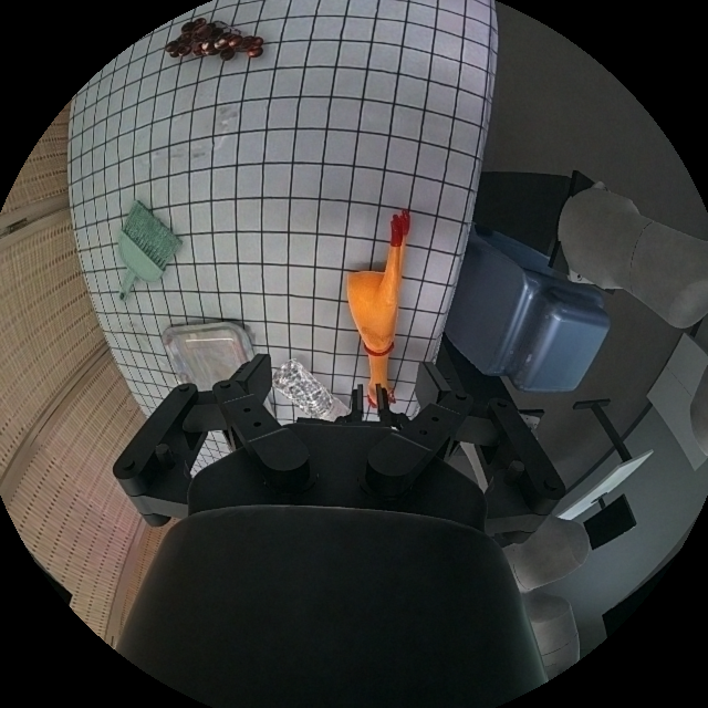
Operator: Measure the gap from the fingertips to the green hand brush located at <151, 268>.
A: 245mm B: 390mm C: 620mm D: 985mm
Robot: B
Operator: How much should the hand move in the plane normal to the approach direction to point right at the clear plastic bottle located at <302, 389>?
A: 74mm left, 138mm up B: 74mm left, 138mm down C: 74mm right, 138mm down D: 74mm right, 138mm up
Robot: B
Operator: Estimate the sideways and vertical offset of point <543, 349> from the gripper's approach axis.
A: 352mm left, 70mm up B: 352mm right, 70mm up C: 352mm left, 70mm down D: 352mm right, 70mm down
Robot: D
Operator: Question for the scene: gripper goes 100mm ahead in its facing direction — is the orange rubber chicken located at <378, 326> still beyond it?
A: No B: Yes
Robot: B
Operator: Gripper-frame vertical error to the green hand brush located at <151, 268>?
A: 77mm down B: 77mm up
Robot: B
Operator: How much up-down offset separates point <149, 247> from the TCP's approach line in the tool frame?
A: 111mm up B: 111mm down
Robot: A
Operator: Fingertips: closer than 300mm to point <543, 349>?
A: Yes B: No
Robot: B
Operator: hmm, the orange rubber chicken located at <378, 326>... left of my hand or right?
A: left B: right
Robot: B
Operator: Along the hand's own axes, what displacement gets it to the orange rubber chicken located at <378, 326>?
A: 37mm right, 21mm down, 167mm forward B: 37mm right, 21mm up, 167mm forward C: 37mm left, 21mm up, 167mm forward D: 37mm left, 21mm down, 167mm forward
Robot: A
